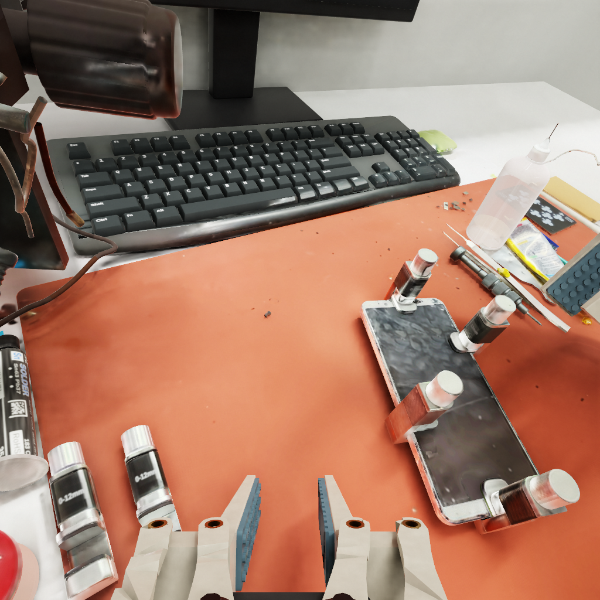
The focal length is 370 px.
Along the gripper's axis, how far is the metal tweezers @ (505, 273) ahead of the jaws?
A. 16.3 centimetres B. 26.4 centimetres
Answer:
A. 16.3 centimetres
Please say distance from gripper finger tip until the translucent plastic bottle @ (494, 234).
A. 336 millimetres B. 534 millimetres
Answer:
A. 336 millimetres
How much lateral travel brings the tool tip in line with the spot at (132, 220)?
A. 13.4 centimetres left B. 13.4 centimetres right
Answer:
A. 13.4 centimetres left
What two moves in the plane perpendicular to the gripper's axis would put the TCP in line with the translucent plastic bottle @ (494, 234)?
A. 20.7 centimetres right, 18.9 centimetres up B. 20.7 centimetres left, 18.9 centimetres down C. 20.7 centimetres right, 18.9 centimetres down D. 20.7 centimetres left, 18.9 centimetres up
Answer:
A. 20.7 centimetres right, 18.9 centimetres up
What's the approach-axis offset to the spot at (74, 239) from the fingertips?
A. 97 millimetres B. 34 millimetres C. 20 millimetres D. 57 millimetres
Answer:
A. 97 millimetres
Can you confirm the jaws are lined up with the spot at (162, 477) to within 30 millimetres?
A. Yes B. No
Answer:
B. No
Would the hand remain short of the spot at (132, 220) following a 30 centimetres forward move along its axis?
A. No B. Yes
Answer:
A. No
